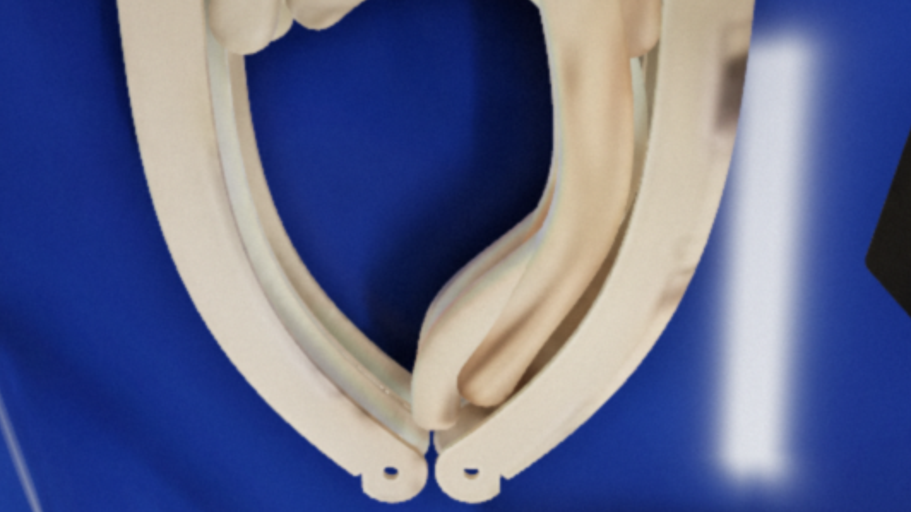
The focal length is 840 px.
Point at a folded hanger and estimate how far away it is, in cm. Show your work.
Location: (637, 257)
Edges: (139, 141), (734, 141)
Span in the image = 734 - 139 = 595 px
Actual span ~ 6.9 cm
Depth = focal length * actual span / span in the image = 840 * 6.9 / 595 = 9.7 cm
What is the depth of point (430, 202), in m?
0.123
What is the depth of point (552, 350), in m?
0.119
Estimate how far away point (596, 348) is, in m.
0.109
